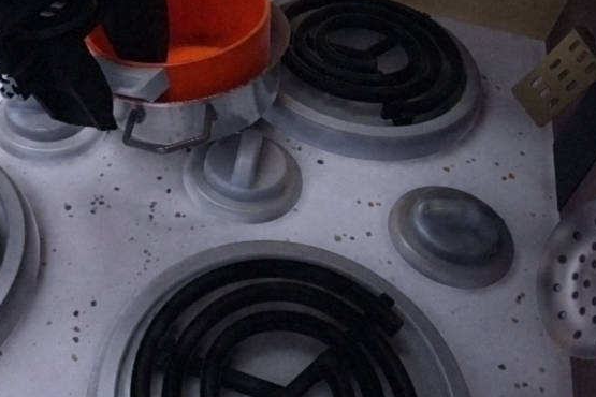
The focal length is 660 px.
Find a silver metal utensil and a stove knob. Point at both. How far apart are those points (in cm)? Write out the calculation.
Silver metal utensil: at (550, 274), depth ≈ 23.6 cm
Stove knob: at (454, 236), depth ≈ 27.5 cm
Gap in the image plane ≈ 2.2 cm
Depth gap = 27.5 − 23.6 = 3.9 cm
Distance = √(gap in the image plane² + depth gap²) = √(2.2² + 3.9²) = 4.5 cm
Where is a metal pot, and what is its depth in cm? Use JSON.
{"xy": [208, 127], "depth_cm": 26.6}
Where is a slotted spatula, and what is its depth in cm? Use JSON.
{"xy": [525, 98], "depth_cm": 29.1}
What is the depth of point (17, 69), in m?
0.22
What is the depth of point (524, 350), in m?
0.25
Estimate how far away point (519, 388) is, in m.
0.24
